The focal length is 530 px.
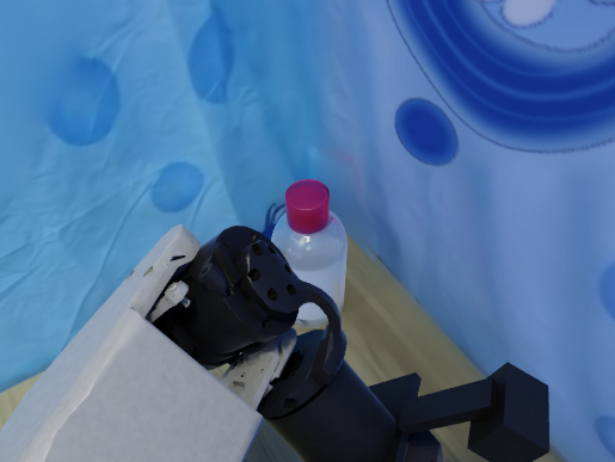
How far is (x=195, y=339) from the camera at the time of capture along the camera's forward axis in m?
0.269

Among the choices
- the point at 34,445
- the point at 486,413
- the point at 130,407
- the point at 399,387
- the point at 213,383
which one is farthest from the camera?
the point at 399,387

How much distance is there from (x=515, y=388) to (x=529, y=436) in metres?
0.026

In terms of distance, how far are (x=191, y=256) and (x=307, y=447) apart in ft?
0.403

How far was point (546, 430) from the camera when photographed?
25.6cm

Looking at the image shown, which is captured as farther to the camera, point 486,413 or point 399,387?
point 399,387

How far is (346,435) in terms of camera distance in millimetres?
283

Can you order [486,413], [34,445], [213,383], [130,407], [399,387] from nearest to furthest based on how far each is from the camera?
[34,445]
[130,407]
[213,383]
[486,413]
[399,387]

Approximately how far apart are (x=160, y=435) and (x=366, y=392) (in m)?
0.127

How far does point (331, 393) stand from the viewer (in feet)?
0.920

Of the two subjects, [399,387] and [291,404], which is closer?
[291,404]

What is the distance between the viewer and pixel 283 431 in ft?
0.939

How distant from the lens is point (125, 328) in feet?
0.723

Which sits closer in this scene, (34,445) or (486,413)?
(34,445)

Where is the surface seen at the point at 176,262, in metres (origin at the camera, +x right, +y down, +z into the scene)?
(-0.065, 0.016, 0.257)

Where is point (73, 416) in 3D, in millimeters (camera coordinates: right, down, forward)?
(-93, 74, 193)

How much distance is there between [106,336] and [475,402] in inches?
6.92

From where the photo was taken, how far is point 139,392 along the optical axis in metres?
0.214

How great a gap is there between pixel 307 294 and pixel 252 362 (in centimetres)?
5.1

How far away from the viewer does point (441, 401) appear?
0.920 ft

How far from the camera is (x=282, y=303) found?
0.864 feet

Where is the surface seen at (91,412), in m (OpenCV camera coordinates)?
(-0.087, 0.074, 0.198)
